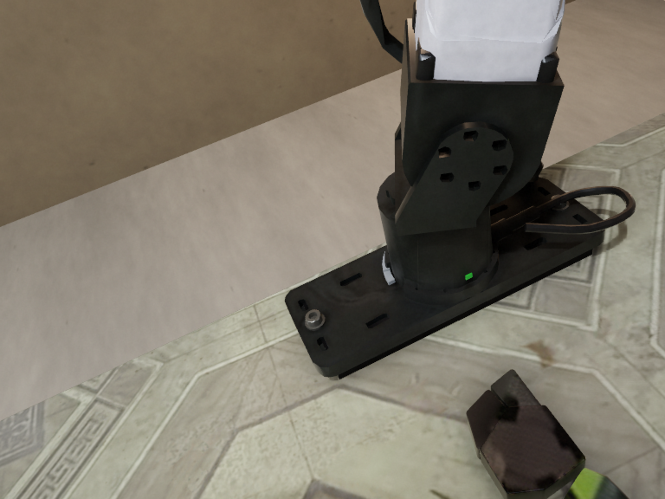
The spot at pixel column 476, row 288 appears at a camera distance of 0.313 m.
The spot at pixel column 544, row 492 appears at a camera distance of 0.237 m.
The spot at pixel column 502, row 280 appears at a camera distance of 0.320 m.
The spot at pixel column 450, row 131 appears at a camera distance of 0.232 m.
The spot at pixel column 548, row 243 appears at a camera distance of 0.332 m.
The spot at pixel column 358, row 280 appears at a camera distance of 0.347 m.
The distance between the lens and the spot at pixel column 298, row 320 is 0.334 m.
